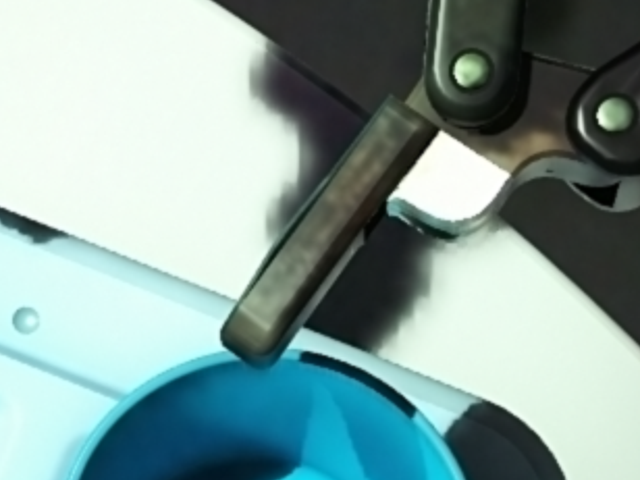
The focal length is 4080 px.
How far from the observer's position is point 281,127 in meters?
0.71

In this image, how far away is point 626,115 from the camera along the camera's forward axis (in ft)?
1.70

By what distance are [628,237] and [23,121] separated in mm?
1106

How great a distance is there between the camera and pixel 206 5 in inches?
28.32

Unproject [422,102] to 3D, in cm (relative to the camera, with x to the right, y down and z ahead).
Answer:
(1.3, -1.8, 52.4)

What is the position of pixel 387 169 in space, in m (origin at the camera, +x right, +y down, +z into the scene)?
(0.009, -0.009, 0.519)

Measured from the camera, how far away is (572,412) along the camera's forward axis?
2.321ft

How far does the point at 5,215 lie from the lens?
60.4cm

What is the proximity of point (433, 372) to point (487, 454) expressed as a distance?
10.7cm

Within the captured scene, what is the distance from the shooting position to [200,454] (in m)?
0.59

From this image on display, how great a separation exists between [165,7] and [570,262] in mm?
1088

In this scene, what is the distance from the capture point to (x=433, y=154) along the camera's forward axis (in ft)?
1.72

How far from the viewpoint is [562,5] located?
5.987ft

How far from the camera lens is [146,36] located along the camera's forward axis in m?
0.72

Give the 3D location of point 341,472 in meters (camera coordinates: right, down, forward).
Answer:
(0.003, 0.033, 0.587)

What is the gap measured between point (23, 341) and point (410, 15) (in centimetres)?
122.8
